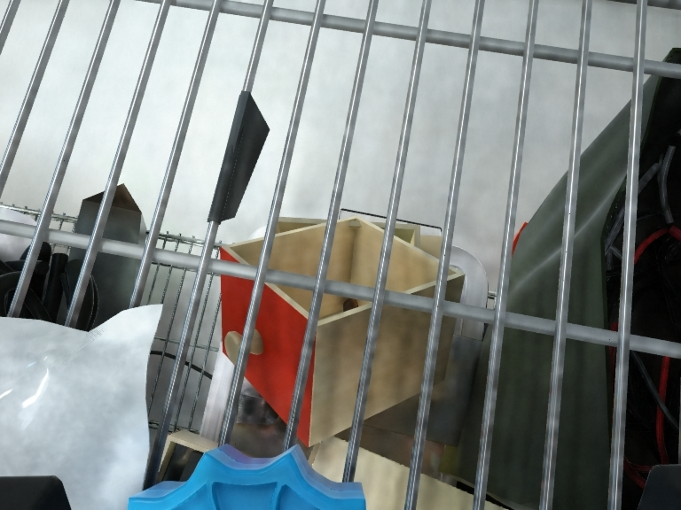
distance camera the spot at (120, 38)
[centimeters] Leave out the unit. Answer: 101.3
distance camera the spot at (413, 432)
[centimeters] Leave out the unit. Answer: 48.8
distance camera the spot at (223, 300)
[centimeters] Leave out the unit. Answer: 39.7
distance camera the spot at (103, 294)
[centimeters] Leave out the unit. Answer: 69.1
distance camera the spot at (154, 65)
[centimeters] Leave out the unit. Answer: 99.9
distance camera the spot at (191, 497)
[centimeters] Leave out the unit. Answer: 13.8
